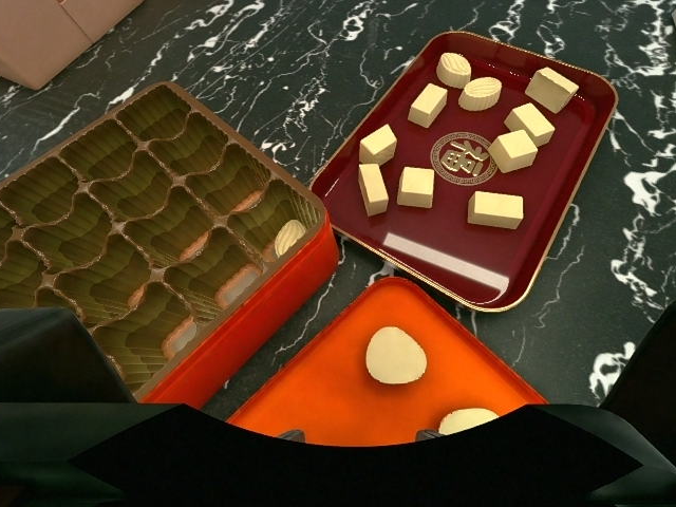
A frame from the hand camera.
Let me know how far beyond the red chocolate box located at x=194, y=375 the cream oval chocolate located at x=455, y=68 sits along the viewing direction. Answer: About 10.1 cm
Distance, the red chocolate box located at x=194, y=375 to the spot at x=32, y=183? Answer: About 17.7 cm
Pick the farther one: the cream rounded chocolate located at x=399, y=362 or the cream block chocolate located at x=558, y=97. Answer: The cream block chocolate
